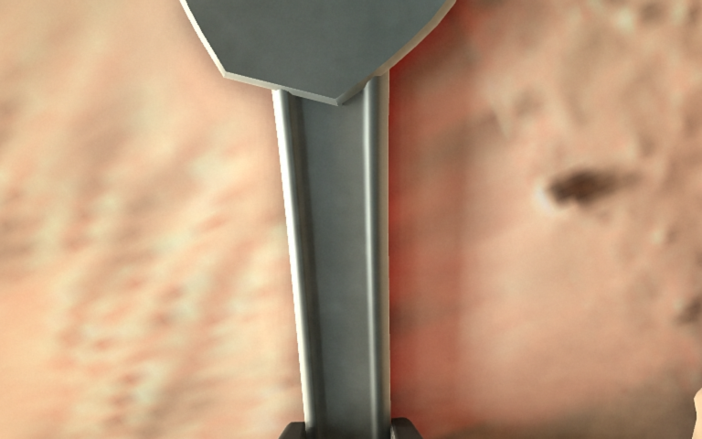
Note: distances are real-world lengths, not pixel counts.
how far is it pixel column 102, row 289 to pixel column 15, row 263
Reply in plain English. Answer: Roughly 1.6 centimetres.
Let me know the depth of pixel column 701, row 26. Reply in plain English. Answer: Pixel column 701, row 26 sits about 7.3 centimetres away.
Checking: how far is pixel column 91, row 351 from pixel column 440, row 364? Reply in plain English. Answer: I'd say 6.5 centimetres.
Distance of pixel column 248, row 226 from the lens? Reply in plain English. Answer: Depth: 9.2 centimetres.
